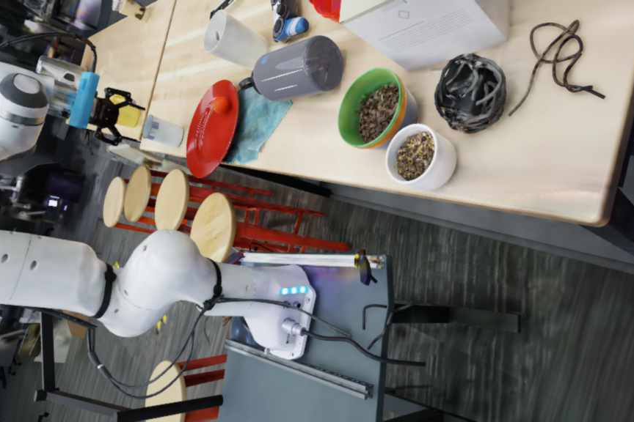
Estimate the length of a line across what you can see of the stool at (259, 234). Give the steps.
Physical span: about 71.5 cm
Edges: (193, 222), (344, 251)
Apparent span = sqrt((344 - 193)^2 + (251 - 222)^2) = 154 px
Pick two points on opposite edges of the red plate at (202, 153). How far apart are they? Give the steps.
Physical span: about 25.6 cm
Edges: (196, 177), (228, 80)
Apparent span = sqrt((228 - 196)^2 + (177 - 80)^2) = 102 px
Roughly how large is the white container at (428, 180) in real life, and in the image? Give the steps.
Physical span: about 9.3 cm
Edges: (389, 142), (451, 173)
Apparent span = sqrt((451 - 389)^2 + (173 - 142)^2) = 69 px
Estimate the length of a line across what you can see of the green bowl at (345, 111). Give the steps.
Physical span: about 12.0 cm
Edges: (351, 145), (389, 69)
Apparent span = sqrt((389 - 351)^2 + (145 - 69)^2) = 85 px
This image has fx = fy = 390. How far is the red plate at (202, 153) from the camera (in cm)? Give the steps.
Distance from the camera = focal length * physical span / apparent span = 390 * 25.6 / 102 = 97.9 cm
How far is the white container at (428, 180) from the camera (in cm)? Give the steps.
Distance from the camera = focal length * physical span / apparent span = 390 * 9.3 / 69 = 52.6 cm
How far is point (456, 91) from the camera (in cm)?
48.3
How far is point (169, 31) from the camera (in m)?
1.443
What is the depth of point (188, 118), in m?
1.174
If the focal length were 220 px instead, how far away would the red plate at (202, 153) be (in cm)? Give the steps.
Distance from the camera = focal length * physical span / apparent span = 220 * 25.6 / 102 = 55.2 cm
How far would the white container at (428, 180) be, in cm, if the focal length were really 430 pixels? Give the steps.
Distance from the camera = focal length * physical span / apparent span = 430 * 9.3 / 69 = 58.0 cm
